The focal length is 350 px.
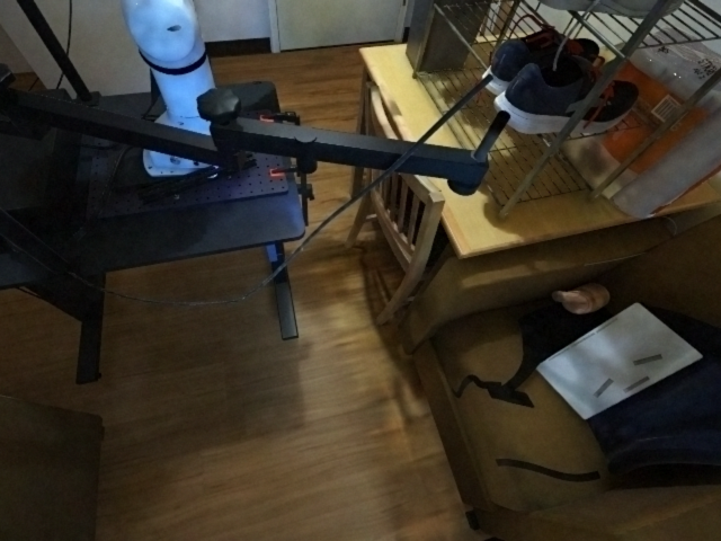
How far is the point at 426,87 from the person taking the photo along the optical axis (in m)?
1.16

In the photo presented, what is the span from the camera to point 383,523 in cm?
123.2

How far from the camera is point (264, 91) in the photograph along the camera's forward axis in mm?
1020

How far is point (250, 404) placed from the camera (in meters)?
1.35

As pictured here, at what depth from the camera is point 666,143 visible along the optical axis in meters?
0.88

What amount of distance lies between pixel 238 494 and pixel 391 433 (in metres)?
0.60

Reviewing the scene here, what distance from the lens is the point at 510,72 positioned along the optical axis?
30.35 inches

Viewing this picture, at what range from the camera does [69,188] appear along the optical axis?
2.476 feet

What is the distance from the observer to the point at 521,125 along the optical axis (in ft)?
2.47

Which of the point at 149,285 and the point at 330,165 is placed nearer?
the point at 149,285

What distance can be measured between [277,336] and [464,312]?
799 mm

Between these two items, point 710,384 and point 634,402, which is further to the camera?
point 634,402

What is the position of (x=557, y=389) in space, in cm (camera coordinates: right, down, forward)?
(55.0, 33.7, 103.4)

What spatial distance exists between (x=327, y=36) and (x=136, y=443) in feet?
8.85

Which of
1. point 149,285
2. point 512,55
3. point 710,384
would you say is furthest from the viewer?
point 149,285

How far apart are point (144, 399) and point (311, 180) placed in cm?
131.7

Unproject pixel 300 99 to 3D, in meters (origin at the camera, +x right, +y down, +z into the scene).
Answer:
(-0.406, -1.116, 2.258)
